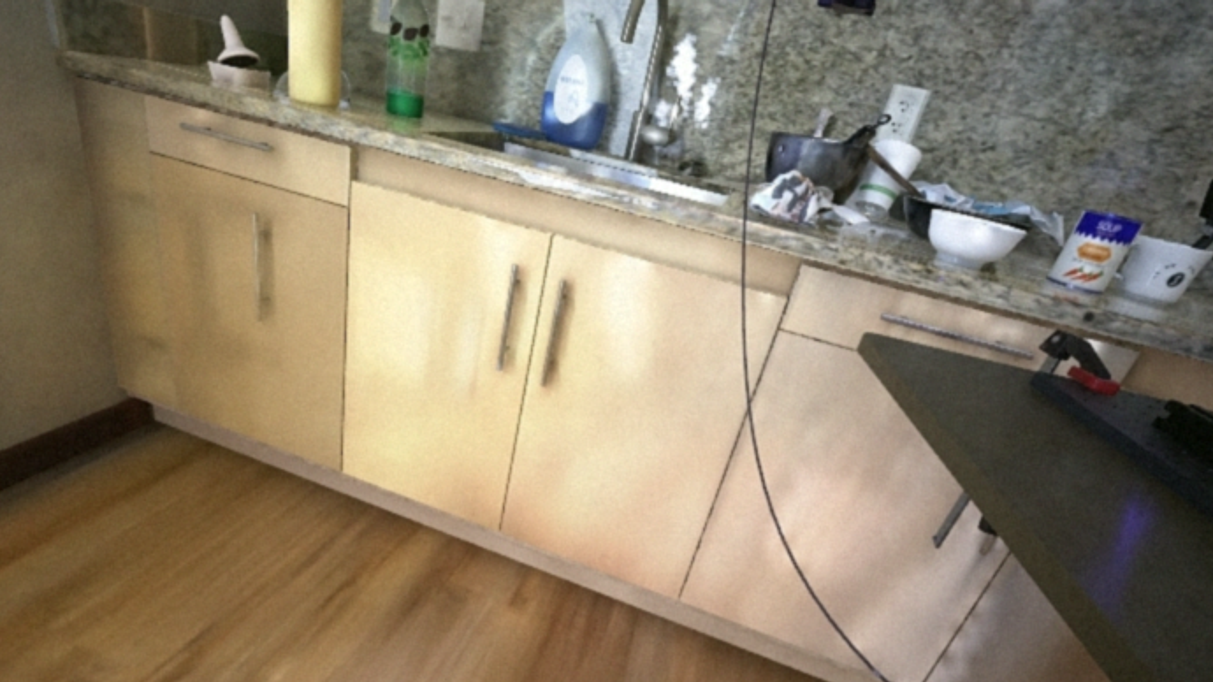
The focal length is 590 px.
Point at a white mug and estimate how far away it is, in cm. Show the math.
Pixel: (1157, 264)
Endpoints: (1154, 301), (1169, 240)
Size in the image = sqrt((1169 - 1154)^2 + (301 - 240)^2) = 63 px
Physical size ≈ 9.3 cm
Distance from the camera = focal length * physical size / size in the image = 590 * 9.3 / 63 = 87.1 cm
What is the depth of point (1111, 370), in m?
0.816
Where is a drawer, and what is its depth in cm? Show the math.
Pixel: (171, 123)
Endpoints: (240, 175), (254, 121)
Size in the image = sqrt((254 - 240)^2 + (175 - 121)^2) = 56 px
Physical size ≈ 10.6 cm
Distance from the camera = focal length * physical size / size in the image = 590 * 10.6 / 56 = 111.7 cm
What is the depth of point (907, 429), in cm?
92.6
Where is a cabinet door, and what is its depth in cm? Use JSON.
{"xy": [452, 341], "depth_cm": 111.5}
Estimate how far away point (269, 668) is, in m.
1.028
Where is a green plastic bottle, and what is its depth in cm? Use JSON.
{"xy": [408, 99], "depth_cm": 125.4}
